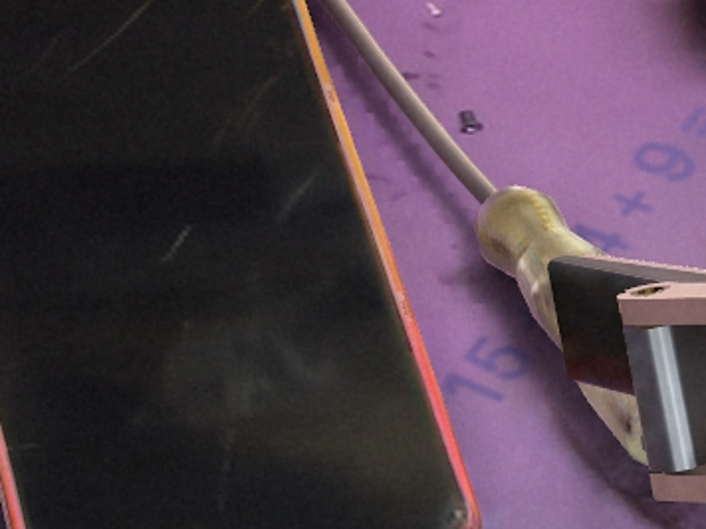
1. Is pixel (x=328, y=58) out past 0.63 metres from the camera?
yes
2. How much is the distance from the black smartphone @ (x=268, y=355) to pixel (x=56, y=492), in meters?
0.049 metres
3. From this vantage point, how far off is the black smartphone @ (x=268, y=355), in meters?
0.792 metres
4. distance from camera to pixel (x=484, y=518), in meters?
0.775 metres
